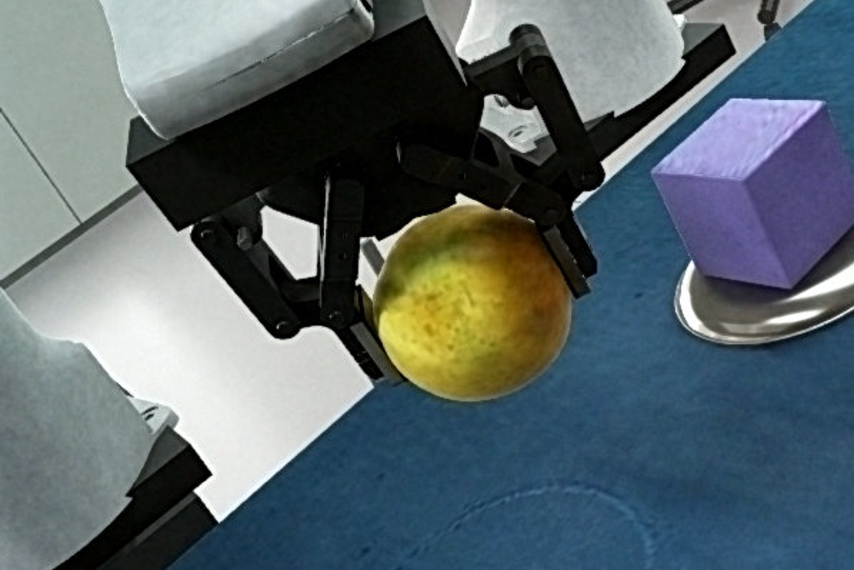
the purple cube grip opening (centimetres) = 9.9
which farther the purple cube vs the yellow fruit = purple cube
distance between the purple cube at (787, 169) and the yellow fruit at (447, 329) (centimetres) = 25.9
